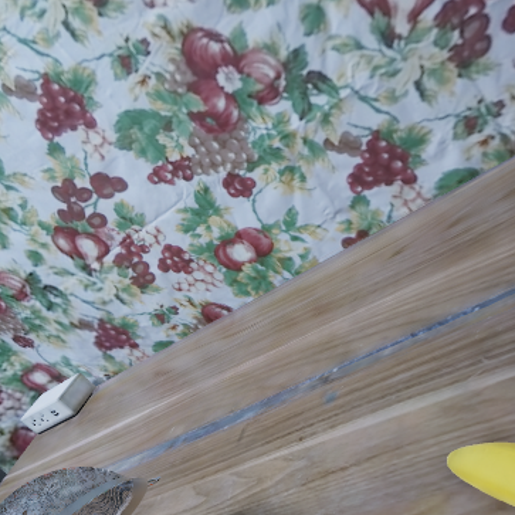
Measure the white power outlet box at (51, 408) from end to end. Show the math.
Physical span: about 15.8 cm
Edge pixels: (25, 424), (94, 384)
Span in pixels = sqrt((94 - 25)^2 + (424 - 384)^2) = 80 px
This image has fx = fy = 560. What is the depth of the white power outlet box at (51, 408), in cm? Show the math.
Distance = focal length * physical span / span in pixels = 560 * 15.8 / 80 = 110.6 cm
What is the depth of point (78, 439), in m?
0.931
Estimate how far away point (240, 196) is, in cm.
78.2
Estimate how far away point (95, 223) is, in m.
0.846
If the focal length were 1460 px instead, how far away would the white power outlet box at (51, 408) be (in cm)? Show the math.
Distance = focal length * physical span / span in pixels = 1460 * 15.8 / 80 = 288.4 cm
